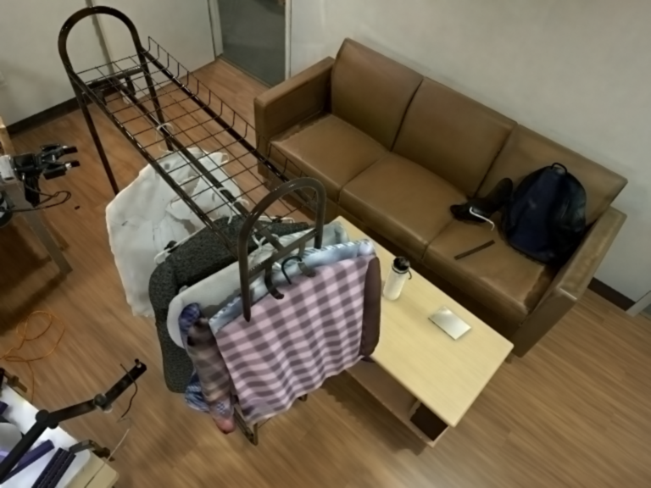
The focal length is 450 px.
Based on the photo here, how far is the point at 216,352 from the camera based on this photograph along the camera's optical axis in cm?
119.6

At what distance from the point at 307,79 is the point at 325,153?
0.478 metres

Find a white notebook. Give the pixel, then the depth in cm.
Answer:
[445,314], 207.1 cm

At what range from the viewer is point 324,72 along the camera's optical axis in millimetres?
2826

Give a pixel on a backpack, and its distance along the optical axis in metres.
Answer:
(550, 202), 2.160 metres

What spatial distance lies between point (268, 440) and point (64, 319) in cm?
127.7

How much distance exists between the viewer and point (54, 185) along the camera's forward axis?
9.846 feet

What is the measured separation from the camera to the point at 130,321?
244.4cm

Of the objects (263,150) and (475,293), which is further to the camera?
(263,150)

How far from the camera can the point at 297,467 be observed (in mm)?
2063

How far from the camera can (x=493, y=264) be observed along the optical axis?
2.279 meters

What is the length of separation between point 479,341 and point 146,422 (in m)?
1.590

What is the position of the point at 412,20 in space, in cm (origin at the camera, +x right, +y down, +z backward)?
(49.3, -126.7, -256.5)

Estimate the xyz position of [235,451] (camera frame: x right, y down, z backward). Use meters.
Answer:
(-0.416, 0.959, -2.083)

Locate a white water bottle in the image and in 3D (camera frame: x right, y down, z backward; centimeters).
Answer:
[398, 267], at (31.2, 9.9, -192.2)

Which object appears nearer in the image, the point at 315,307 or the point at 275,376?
the point at 315,307

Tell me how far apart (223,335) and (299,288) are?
21.6cm

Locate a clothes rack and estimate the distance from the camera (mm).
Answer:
(320, 214), 1000 mm

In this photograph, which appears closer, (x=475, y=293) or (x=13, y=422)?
(x=13, y=422)

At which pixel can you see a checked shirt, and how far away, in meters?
[288, 356], 1.353 meters

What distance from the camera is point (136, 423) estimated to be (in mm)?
2128

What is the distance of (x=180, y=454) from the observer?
2060 millimetres
